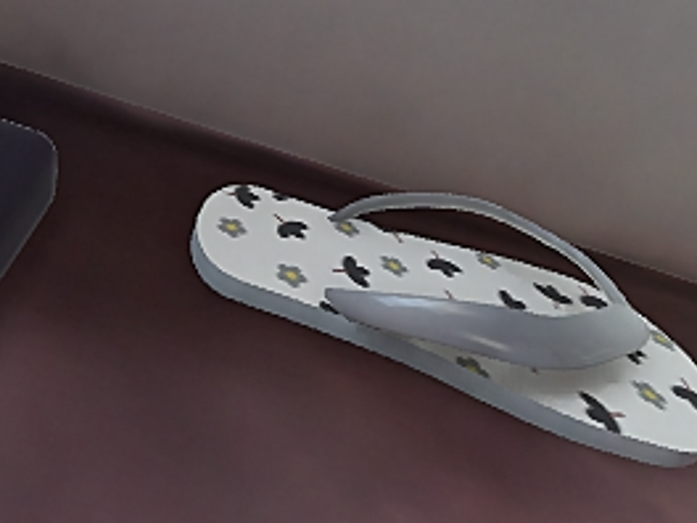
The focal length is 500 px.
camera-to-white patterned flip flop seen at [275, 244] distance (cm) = 21.8
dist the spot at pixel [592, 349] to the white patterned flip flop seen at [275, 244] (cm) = 12.2
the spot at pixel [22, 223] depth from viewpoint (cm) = 14.9
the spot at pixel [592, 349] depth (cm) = 20.6
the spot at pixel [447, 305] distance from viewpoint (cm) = 19.5
